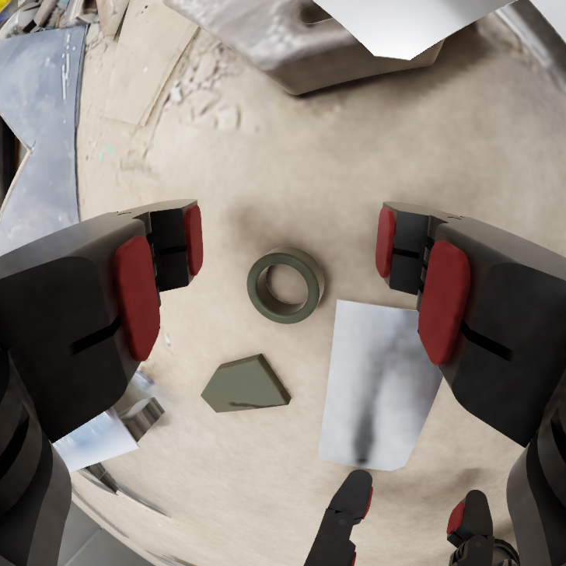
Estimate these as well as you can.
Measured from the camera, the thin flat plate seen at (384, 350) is 22 centimetres away.
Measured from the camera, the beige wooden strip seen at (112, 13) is 17 centimetres away.
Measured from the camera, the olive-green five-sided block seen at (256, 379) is 26 centimetres away.
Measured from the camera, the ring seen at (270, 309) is 22 centimetres away.
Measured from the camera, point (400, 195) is 18 centimetres away.
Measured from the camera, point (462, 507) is 19 centimetres away.
